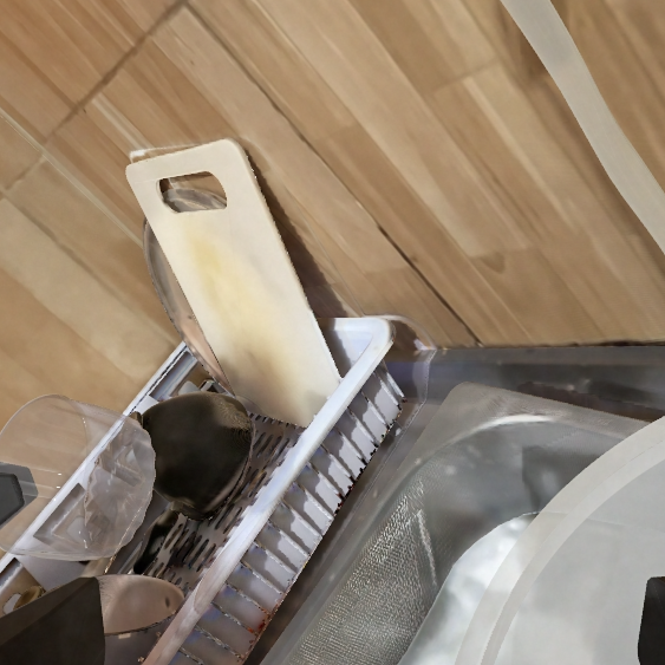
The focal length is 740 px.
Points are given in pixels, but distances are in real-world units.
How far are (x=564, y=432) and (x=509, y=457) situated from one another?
3.6 centimetres

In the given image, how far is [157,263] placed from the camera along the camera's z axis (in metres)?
0.801

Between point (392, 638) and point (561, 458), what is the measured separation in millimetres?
131

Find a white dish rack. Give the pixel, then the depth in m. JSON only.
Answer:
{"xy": [226, 593], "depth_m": 0.538}

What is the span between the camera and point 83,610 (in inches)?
3.97

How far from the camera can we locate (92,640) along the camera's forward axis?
105 mm

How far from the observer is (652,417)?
48.0cm

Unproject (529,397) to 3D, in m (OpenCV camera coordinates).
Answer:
(0.100, 0.033, 0.377)

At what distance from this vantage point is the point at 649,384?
18.85 inches

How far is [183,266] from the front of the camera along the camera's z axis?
728 mm

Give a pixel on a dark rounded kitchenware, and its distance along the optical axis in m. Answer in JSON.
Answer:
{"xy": [191, 425], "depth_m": 0.705}

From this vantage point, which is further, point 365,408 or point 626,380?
point 365,408

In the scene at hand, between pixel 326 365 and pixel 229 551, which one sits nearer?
pixel 229 551

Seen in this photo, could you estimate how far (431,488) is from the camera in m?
0.391

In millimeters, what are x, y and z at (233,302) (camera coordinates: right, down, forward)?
(-93, -28, 696)

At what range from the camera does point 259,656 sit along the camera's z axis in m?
0.580

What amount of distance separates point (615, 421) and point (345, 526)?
32.8 cm

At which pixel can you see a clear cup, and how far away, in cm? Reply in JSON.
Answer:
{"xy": [97, 463], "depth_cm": 34.0}

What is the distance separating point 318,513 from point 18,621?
0.518 meters

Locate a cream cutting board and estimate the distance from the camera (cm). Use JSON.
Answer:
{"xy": [266, 372], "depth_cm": 72.7}
